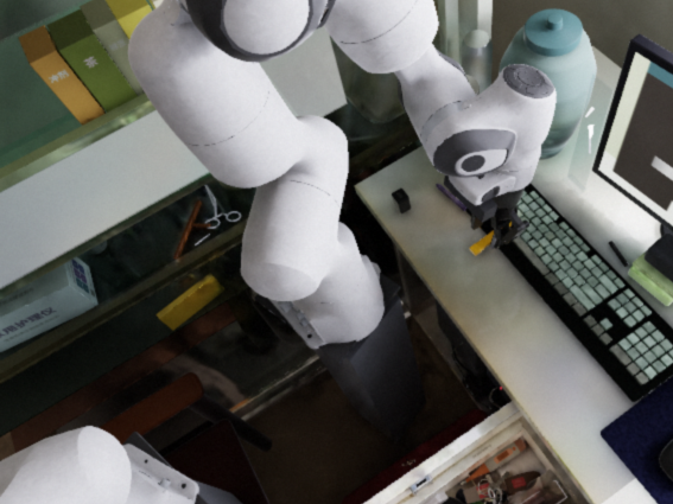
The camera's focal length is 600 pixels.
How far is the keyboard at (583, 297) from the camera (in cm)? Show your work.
True size ≈ 12.8 cm
Edges: (561, 320), (614, 269)
Size in the image = √((614 - 561)² + (320 - 269)²) = 74 px
Depth = focal length · true size / size in the image = 600 · 12.8 / 74 = 103.8 cm
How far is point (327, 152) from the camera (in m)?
0.730
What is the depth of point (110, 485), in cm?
61.0
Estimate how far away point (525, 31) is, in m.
0.950
